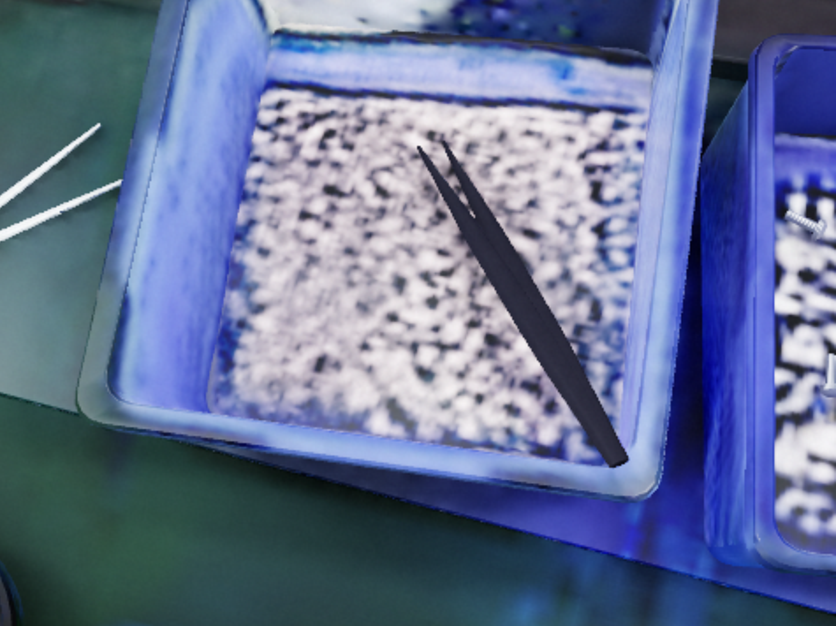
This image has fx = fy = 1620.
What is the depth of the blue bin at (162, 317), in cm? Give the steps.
Real span: about 13.1 cm
Edges: (123, 172), (689, 240)
Span in pixels = sqrt((689 - 123)^2 + (240 - 172)^2) = 570 px
Distance = focal length * real span / span in pixels = 1620 * 13.1 / 570 = 37.2 cm
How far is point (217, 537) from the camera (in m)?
0.42
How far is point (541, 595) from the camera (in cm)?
40.3
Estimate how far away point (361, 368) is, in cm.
41.0
